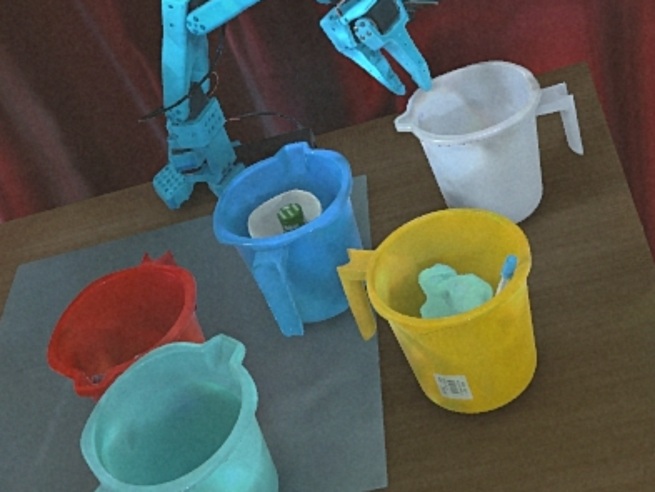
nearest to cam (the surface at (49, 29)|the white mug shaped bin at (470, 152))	The white mug shaped bin at (470, 152)
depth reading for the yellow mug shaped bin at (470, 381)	78.9 cm
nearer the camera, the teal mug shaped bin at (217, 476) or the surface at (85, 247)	The teal mug shaped bin at (217, 476)
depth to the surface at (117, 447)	78.4 cm
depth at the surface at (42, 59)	144.7 cm
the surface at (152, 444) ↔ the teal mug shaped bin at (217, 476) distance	11.5 cm
